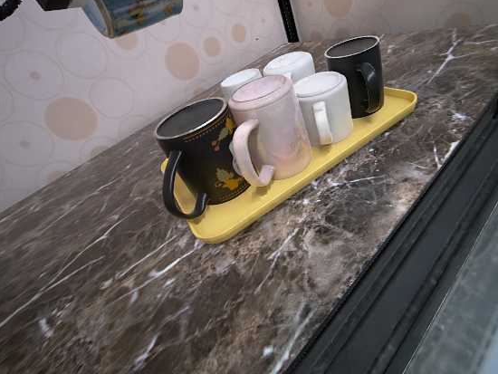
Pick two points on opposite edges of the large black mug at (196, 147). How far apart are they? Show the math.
Physical size: about 14.6 cm
Endpoints: (187, 105), (209, 205)
Apparent size = sqrt((209 - 187)^2 + (205 - 105)^2) = 102 px
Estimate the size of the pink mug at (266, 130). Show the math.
Physical size: about 13.8 cm
Endpoints: (252, 80), (281, 180)
Apparent size = sqrt((281 - 252)^2 + (180 - 80)^2) = 104 px
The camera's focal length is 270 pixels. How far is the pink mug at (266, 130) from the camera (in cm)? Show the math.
Distance from the camera = focal length * physical size / apparent size = 270 * 13.8 / 104 = 35.8 cm
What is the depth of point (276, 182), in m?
0.373
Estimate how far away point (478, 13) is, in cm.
62.6
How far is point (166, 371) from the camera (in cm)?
22.9
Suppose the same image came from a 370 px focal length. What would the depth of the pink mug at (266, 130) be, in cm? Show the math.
Distance from the camera = focal length * physical size / apparent size = 370 * 13.8 / 104 = 49.1 cm
